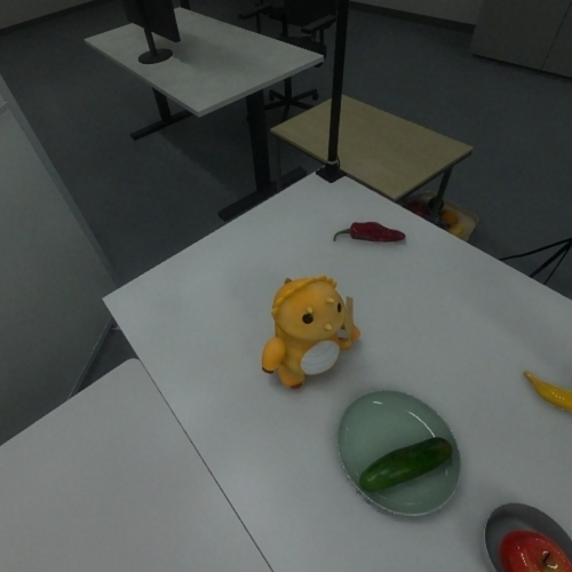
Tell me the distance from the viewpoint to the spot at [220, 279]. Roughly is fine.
96 cm

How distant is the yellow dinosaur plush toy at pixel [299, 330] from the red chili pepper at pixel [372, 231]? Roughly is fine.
46 cm

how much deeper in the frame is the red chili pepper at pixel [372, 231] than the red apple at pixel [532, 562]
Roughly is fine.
44 cm

